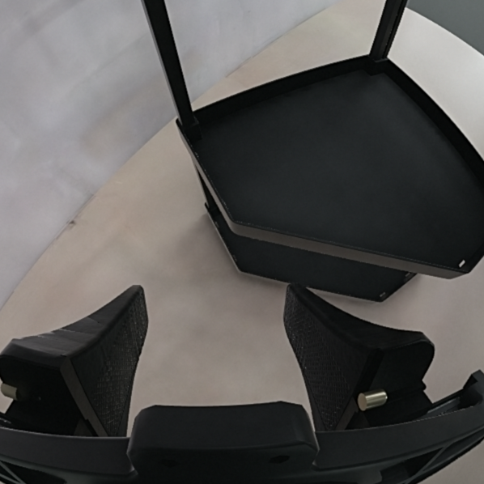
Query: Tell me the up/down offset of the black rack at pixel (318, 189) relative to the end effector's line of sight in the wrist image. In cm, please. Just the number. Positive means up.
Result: +4
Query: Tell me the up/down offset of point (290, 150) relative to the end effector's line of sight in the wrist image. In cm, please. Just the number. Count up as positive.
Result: +6
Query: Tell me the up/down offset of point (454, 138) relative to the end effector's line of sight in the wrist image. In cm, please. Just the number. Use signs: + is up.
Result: +9
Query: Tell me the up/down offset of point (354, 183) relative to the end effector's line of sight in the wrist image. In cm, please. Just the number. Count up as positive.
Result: +4
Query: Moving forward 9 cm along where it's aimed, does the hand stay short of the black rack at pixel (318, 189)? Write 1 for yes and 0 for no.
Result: 0
